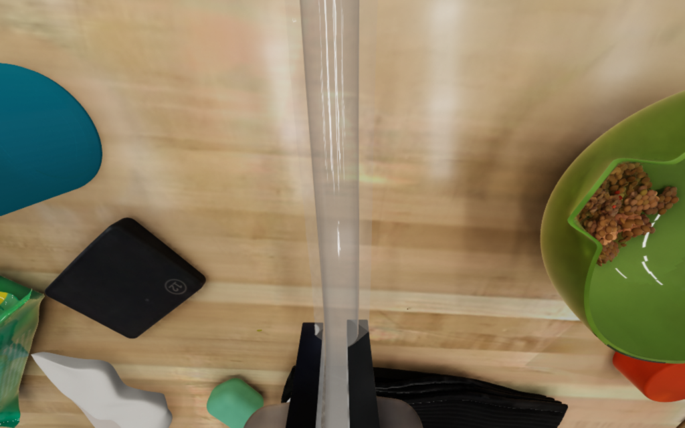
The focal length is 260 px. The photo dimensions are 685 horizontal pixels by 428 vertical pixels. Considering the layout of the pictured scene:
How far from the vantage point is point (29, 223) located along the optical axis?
0.766ft

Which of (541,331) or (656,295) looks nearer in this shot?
(656,295)

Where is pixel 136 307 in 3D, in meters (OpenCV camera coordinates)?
(-0.202, 0.091, 0.255)

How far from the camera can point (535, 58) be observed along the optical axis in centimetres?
18.2

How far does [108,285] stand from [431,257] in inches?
11.85

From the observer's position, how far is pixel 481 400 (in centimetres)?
30.3

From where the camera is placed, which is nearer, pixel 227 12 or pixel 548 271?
pixel 227 12

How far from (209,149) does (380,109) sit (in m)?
0.137

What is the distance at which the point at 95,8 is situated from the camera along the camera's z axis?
169mm

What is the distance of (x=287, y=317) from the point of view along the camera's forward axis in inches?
11.10

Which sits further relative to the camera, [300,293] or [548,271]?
[300,293]

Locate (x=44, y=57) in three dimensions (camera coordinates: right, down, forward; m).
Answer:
(-0.206, -0.108, 0.180)

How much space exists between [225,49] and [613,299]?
36.4 cm

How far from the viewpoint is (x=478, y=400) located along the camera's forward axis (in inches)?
11.95

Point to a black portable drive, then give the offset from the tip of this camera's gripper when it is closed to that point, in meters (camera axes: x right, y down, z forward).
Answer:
[126,291], offset (-0.200, 0.024, 0.144)

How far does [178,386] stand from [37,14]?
0.384 meters

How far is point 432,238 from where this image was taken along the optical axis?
0.794ft

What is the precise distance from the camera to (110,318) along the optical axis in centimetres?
26.2
